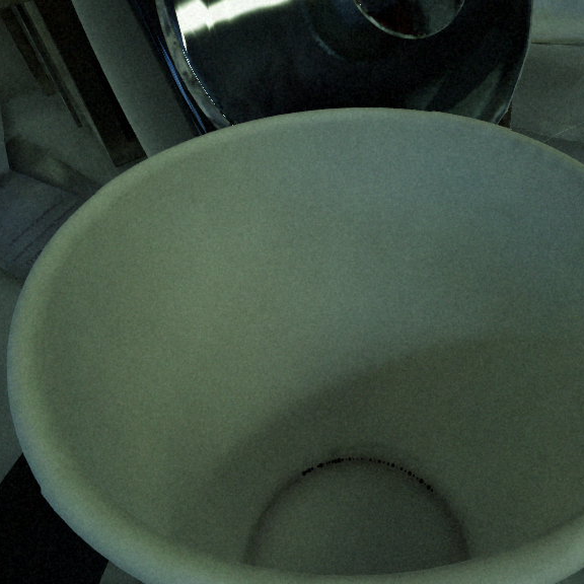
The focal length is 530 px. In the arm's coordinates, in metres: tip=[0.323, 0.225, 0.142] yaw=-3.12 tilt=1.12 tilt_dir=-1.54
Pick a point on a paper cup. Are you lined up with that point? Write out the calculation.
Paper cup: pixel (296, 286)
Where the gripper would land if lowered straight down: (359, 512)
Offset right in the image ≈ -0.013 m
Offset up in the image ≈ 0.034 m
Image right, in the arm's axes = (cos(yaw), sin(yaw)) = (cos(-3.12), sin(-3.12)) = (-1.000, -0.022)
Image up, in the arm's axes = (-sin(yaw), cos(yaw)) = (0.022, -1.000)
Move = offset right · image right + offset up · image up = -0.013 · (-1.000, -0.022) + 0.034 · (0.022, -1.000) = (0.014, -0.034) m
New position = tip + move = (0.323, 0.225) + (0.014, -0.034) = (0.337, 0.191) m
Distance to move = √(0.014² + (-0.034)²) = 0.037 m
Lined up (within 0.02 m)? 0.037 ≥ 0.02, so no
